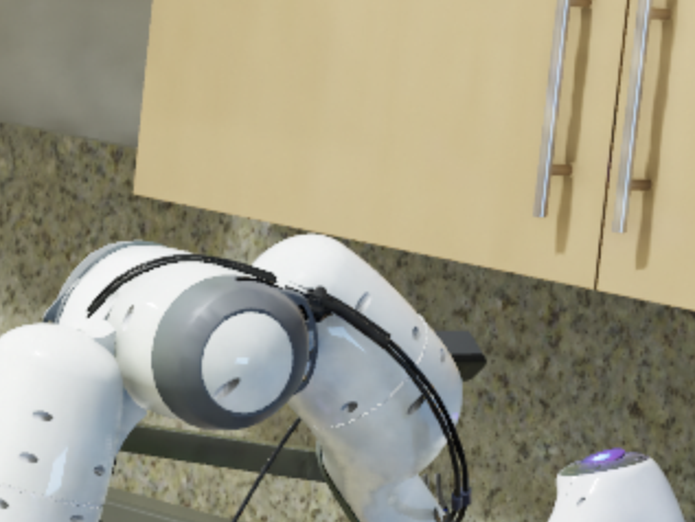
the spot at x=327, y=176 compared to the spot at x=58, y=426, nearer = The spot at x=58, y=426.
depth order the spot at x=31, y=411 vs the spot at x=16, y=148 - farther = The spot at x=16, y=148.
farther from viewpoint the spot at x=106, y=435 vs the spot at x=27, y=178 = The spot at x=27, y=178.
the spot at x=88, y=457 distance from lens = 2.93 m.
